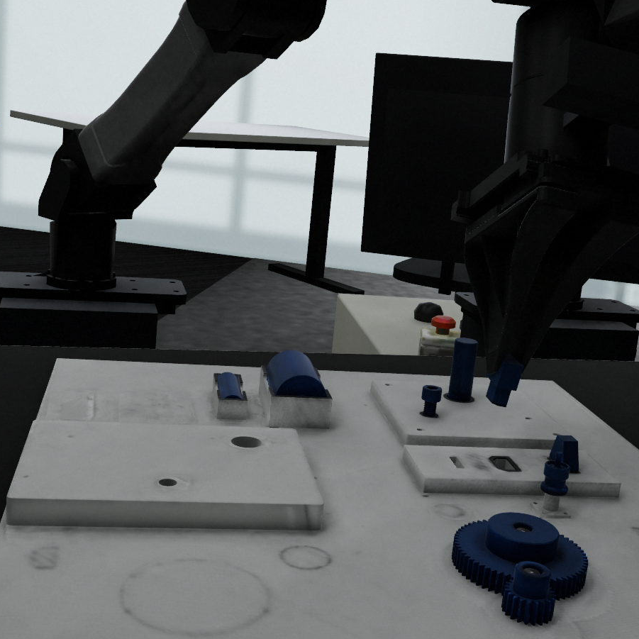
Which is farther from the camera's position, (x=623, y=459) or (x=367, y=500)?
(x=623, y=459)

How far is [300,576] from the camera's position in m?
0.445

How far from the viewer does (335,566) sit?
1.503ft

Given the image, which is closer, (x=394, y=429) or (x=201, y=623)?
(x=201, y=623)

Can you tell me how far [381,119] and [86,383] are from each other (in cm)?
134.1

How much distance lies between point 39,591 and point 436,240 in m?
1.572

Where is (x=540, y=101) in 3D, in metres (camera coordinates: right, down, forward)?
(0.122, -0.120, 0.544)

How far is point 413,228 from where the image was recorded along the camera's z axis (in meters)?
1.929

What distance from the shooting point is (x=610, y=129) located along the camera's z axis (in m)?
1.798

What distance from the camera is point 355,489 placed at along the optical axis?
0.545 meters

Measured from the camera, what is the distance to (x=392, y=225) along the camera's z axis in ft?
6.405

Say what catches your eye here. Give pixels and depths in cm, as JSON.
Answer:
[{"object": "small blue gear", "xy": [518, 592], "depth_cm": 42.7}, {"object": "large blue cylinder", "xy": [300, 376], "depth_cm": 62.7}, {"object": "blue stepped cylinder", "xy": [557, 472], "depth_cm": 52.9}]

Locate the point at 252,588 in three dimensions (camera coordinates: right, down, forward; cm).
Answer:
(-2.9, 11.6, 43.2)

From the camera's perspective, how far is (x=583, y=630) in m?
0.424

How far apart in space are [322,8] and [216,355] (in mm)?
284

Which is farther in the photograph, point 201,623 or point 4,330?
point 4,330

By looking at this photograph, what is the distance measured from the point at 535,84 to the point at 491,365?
0.528 ft

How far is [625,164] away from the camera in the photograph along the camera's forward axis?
1.796 m
